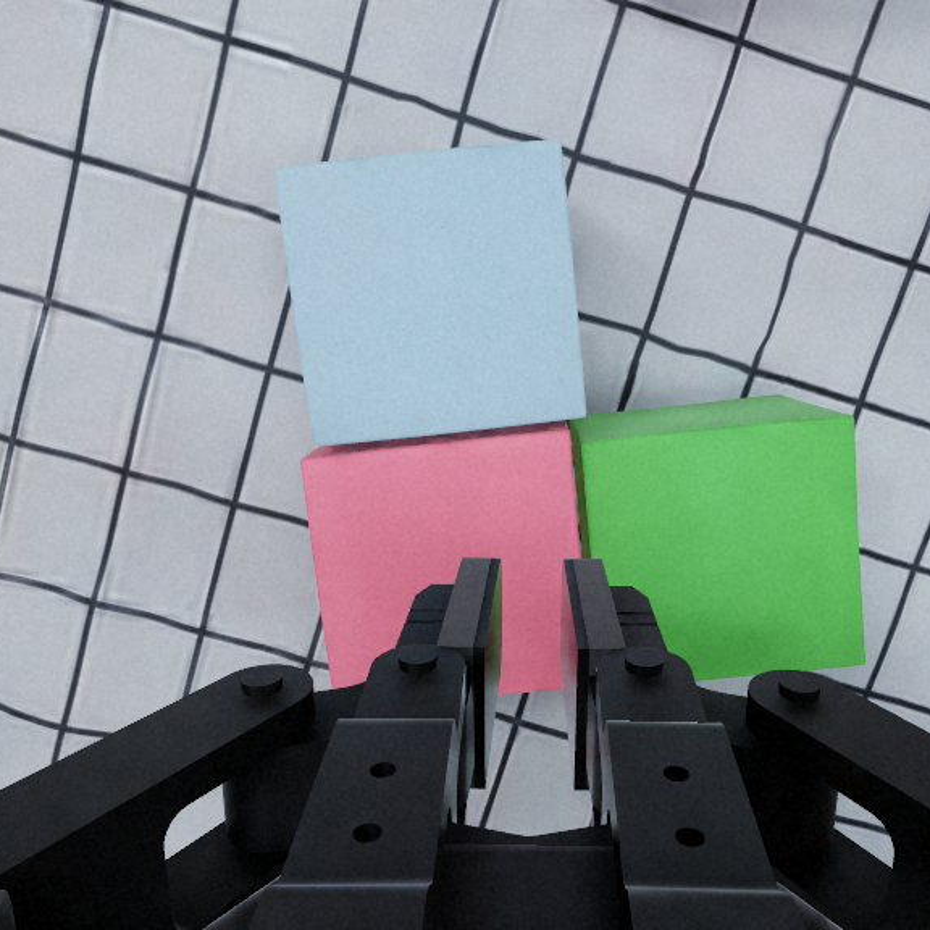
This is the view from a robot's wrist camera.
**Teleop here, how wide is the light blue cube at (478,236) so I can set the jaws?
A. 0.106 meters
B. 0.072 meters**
B. 0.072 meters

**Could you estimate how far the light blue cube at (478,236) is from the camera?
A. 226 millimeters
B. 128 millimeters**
A. 226 millimeters

